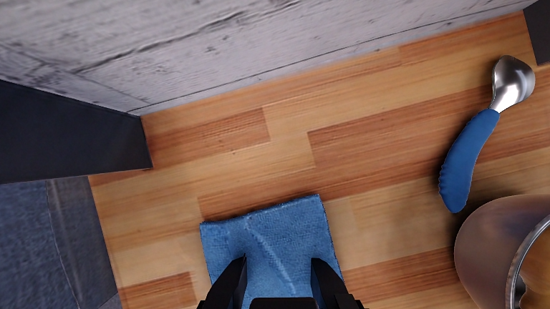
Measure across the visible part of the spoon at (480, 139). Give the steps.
Real span ≈ 12.1 cm
Endpoints: (445, 206), (522, 61)
Span in pixels = √((522 - 445)² + (206 - 61)²) = 164 px
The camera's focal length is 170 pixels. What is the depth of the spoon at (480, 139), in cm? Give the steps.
Distance from the camera = focal length × real span / span in pixels = 170 × 12.1 / 164 = 12.5 cm
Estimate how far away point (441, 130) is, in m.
0.136
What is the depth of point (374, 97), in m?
0.137
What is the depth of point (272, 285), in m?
0.131
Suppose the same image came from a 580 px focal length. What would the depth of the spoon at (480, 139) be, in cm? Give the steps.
Distance from the camera = focal length × real span / span in pixels = 580 × 12.1 / 164 = 42.8 cm
